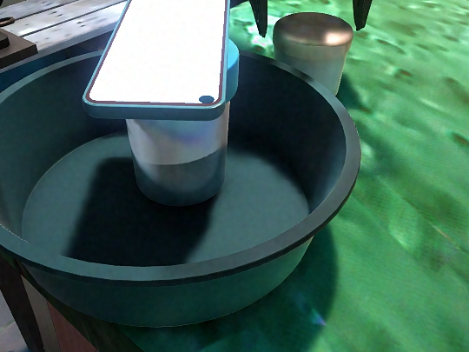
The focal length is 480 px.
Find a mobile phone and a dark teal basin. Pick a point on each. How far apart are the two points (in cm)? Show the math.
Mobile phone: pixel (149, 49), depth: about 30.2 cm
Dark teal basin: pixel (136, 249), depth: about 33.8 cm
Difference across the image: about 12.9 cm
Depth difference = 33.8 - 30.2 = 3.6 cm
Total distance = sqrt(difference across the image^2 + depth difference^2) = sqrt(12.9^2 + 3.6^2) = 13.4 cm
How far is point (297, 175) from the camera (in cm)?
39.4
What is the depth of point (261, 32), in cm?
45.5
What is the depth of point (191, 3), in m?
0.358
